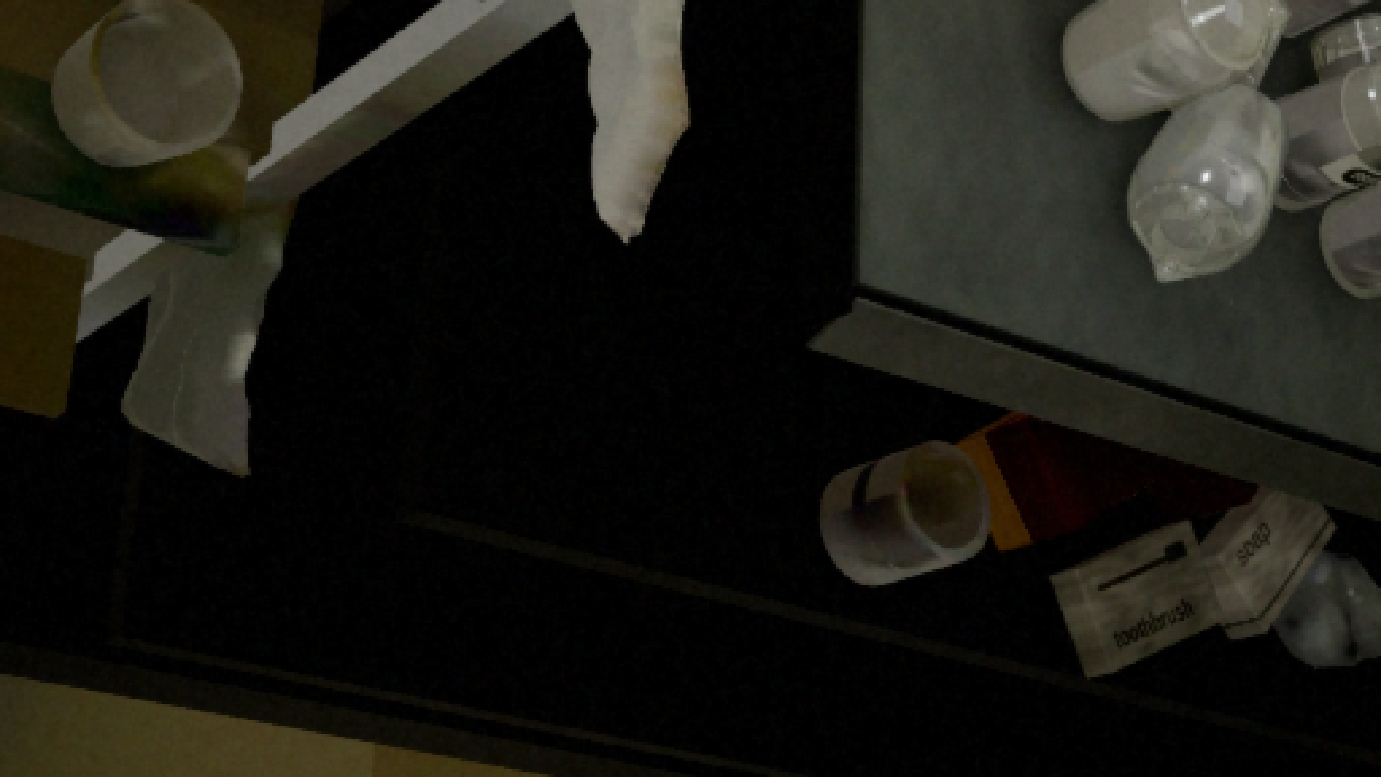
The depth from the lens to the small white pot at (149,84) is 1.4 metres.
